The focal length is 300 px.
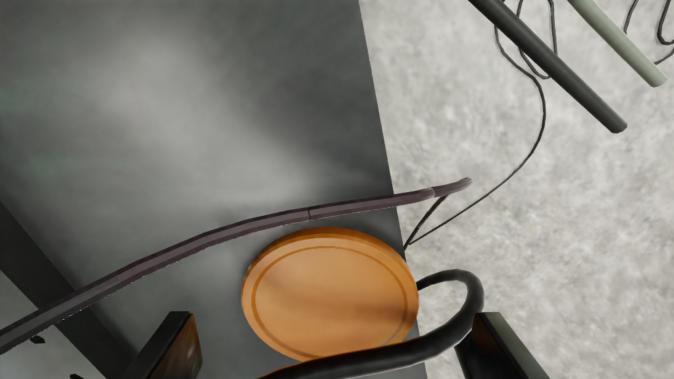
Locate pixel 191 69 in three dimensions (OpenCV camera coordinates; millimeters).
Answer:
(-41, -34, 84)

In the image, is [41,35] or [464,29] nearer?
[41,35]

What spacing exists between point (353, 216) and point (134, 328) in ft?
0.37

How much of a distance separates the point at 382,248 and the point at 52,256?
12.7cm

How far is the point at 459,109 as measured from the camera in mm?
921

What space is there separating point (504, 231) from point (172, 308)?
4.023ft

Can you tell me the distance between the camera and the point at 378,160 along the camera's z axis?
0.09 meters

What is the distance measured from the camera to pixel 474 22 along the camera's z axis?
2.673ft

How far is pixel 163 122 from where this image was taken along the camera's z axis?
91mm

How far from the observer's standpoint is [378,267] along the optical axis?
10.5 centimetres

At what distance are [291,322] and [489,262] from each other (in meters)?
1.26

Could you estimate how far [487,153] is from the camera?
0.98m

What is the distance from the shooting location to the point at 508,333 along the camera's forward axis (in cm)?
8.1

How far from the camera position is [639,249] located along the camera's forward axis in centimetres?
115.1

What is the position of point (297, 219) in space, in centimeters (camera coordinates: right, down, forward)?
(-1.1, 0.8, 8.1)

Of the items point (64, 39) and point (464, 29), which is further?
point (464, 29)

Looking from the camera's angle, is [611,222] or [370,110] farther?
[611,222]

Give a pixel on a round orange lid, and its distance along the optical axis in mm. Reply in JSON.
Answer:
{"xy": [295, 277], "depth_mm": 109}
